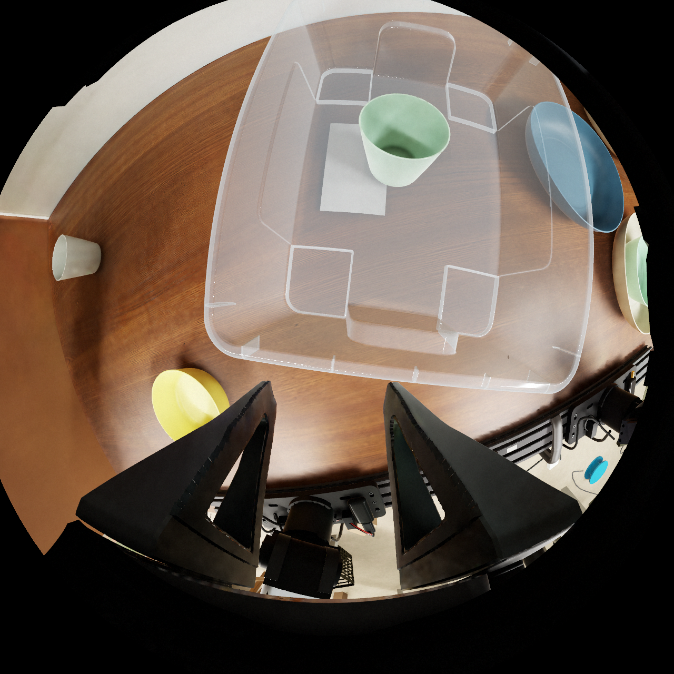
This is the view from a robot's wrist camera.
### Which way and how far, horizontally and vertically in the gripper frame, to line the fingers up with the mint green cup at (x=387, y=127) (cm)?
5.4 cm right, 15.4 cm up

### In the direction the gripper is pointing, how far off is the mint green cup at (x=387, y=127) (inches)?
7.8 in

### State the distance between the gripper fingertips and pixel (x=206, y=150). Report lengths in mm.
367 mm

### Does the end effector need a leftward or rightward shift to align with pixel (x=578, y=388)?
right

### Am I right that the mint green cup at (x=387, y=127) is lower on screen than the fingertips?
no

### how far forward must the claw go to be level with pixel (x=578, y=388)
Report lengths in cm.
10.6 cm

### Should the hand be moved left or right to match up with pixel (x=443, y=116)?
right

